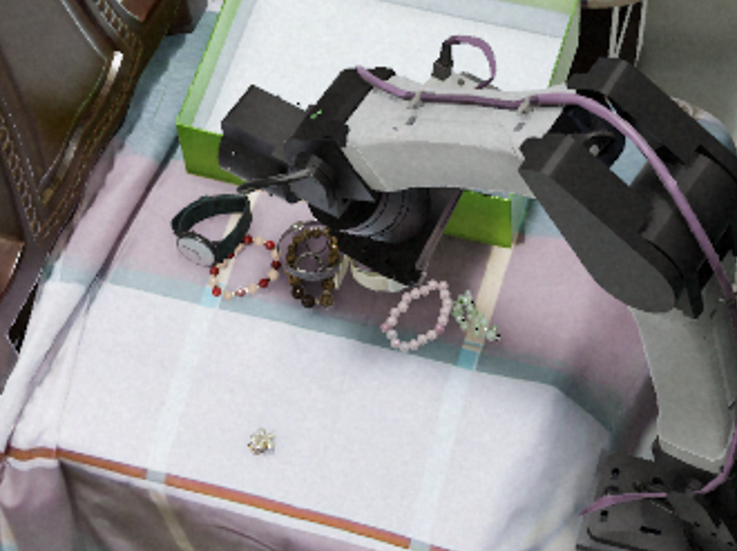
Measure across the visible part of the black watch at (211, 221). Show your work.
Physical span ≈ 5.3 cm
Edge pixels: (192, 202), (237, 247)
Apparent span = √((237 − 192)² + (247 − 202)²) = 64 px
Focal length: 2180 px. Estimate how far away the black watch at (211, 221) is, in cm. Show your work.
Depth = focal length × physical span ÷ apparent span = 2180 × 5.3 ÷ 64 = 180.5 cm
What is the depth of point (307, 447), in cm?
167.1
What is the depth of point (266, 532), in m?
1.656
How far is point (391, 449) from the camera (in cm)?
166.2
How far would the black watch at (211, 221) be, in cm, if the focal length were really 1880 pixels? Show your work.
Depth = focal length × physical span ÷ apparent span = 1880 × 5.3 ÷ 64 = 155.7 cm
